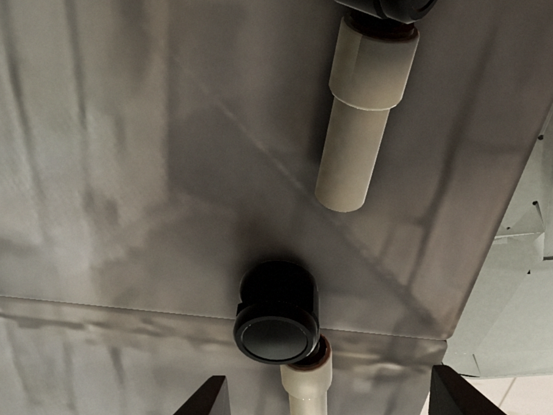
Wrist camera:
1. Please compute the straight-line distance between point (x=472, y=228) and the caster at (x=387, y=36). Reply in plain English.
The vector from point (x=472, y=228) to the caster at (x=387, y=36) has a length of 9 cm.
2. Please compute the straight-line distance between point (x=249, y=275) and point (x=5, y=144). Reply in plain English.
The vector from point (x=249, y=275) to point (x=5, y=144) has a length of 9 cm.
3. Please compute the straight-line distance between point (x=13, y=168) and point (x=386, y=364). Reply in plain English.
The vector from point (x=13, y=168) to point (x=386, y=364) has a length of 16 cm.
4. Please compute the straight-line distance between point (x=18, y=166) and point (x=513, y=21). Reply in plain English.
The vector from point (x=18, y=166) to point (x=513, y=21) has a length of 16 cm.
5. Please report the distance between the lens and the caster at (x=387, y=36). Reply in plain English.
Measured from the camera, the caster at (x=387, y=36) is 14 cm away.
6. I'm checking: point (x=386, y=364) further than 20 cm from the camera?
yes
